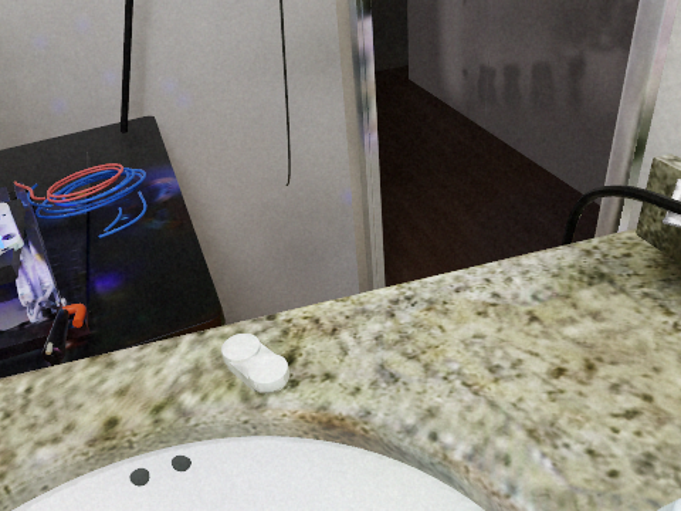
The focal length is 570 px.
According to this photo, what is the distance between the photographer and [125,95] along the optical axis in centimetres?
120.2

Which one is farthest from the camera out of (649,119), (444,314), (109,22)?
(109,22)

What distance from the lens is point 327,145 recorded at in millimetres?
1528

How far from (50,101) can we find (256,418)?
117.6 cm

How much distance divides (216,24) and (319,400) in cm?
113.5

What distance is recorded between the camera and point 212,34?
4.269ft

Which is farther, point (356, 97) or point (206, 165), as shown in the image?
point (206, 165)

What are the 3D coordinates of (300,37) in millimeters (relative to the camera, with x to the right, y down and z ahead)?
(-99, -525, 1363)

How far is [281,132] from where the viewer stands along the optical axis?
4.830 feet

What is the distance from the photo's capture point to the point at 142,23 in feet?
4.09

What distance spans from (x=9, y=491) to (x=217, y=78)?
1.16 m

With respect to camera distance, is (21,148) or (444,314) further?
(21,148)

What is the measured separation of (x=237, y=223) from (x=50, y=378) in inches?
45.55

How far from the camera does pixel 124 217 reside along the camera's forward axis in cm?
89.9

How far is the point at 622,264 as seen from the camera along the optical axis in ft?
1.63

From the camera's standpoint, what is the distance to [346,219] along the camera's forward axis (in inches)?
65.58

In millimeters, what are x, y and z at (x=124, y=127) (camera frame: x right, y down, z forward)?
(-485, -288, 1235)

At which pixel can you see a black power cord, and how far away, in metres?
[583,200], 0.495 metres
